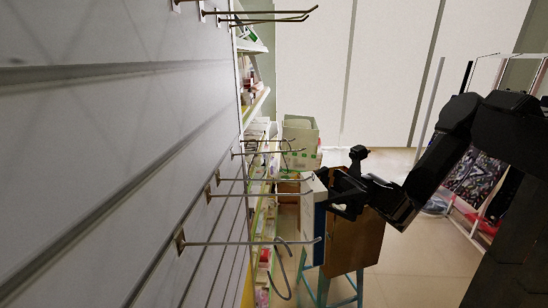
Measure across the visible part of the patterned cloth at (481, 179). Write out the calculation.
Real span ≈ 20.7 cm
Endpoints: (469, 171), (493, 188)
Span in the image = √((493 - 469)² + (188 - 171)²) = 29 px
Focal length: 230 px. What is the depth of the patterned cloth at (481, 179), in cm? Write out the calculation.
Depth = focal length · real span / span in the image = 230 · 20.7 / 29 = 164.2 cm
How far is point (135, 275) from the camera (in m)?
0.221
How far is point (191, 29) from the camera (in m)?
0.345
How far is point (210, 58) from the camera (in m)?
0.426
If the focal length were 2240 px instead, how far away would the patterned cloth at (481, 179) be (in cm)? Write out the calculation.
Depth = focal length · real span / span in the image = 2240 · 20.7 / 29 = 1598.9 cm
